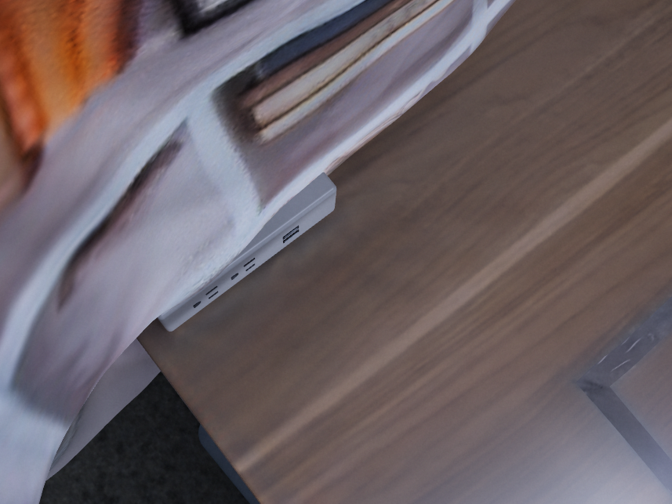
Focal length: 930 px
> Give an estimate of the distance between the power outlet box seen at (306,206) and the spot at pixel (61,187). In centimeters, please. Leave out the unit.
23.3
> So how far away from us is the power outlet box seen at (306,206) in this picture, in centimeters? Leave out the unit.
58.6
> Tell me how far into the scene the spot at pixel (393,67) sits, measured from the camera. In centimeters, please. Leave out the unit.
55.8
